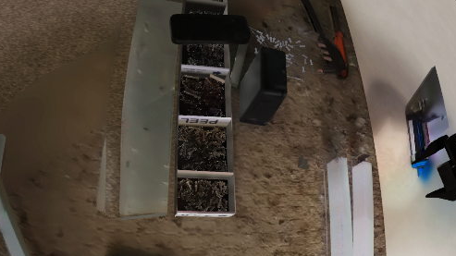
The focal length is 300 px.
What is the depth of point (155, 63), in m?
0.548
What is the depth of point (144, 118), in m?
0.507
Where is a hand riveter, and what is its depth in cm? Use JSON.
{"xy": [333, 54], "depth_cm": 72.8}
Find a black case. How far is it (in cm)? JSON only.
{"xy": [229, 31], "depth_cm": 59.7}
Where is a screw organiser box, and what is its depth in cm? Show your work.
Location: (230, 199)
Endpoints: (175, 130), (231, 130)
Size in pixels = 231 - 175 = 56 px
Physical size ≈ 10.5 cm
Depth = focal length · physical size / size in pixels = 300 · 10.5 / 56 = 56.2 cm
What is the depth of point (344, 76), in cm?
71.6
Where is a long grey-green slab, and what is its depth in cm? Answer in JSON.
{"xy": [149, 111], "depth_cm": 51.3}
